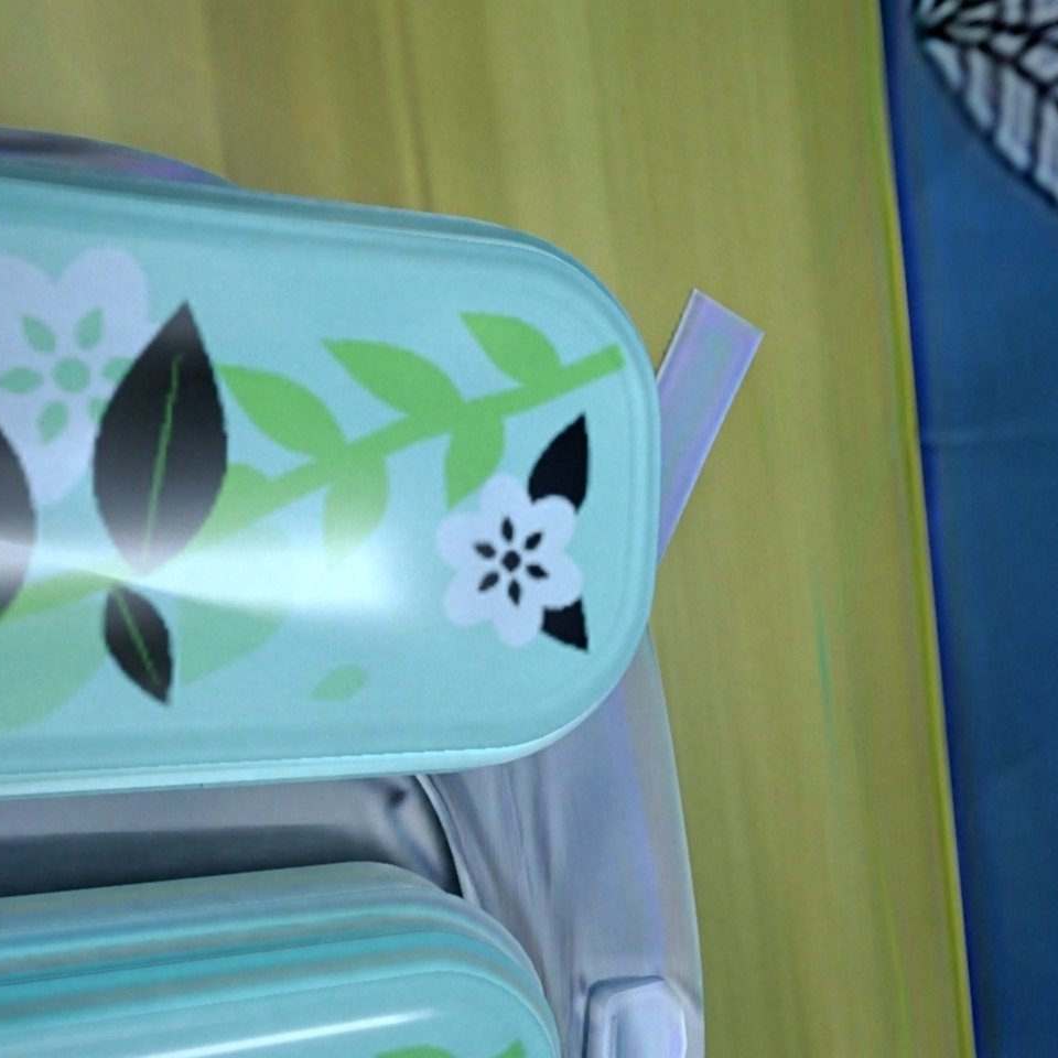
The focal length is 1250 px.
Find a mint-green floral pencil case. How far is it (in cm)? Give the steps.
Pixel: (83, 528)
Endpoints: (211, 185), (211, 787)
Size in pixels = 787 - 185 = 602 px
Actual size ≈ 7.3 cm
Depth = focal length · actual size / size in pixels = 1250 · 7.3 / 602 = 15.2 cm
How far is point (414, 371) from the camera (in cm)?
15.4
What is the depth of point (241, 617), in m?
0.15
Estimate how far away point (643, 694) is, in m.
0.26
